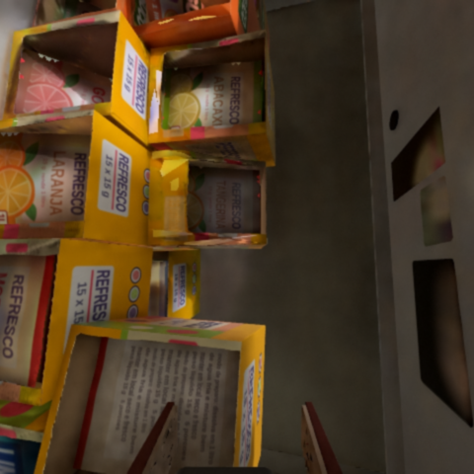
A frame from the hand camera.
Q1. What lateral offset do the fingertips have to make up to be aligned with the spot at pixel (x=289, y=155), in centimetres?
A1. right 8.0 cm

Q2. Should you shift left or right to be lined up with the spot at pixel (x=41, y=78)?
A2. left

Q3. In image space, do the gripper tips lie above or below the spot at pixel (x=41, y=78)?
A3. below

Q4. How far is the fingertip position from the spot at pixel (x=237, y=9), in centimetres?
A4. 31.9 cm

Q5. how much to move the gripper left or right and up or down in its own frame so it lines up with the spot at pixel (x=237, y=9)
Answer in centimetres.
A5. left 0.7 cm and up 30.5 cm

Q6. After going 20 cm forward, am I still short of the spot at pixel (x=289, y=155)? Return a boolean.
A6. true

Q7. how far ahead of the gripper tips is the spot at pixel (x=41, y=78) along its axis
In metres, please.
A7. 0.101 m

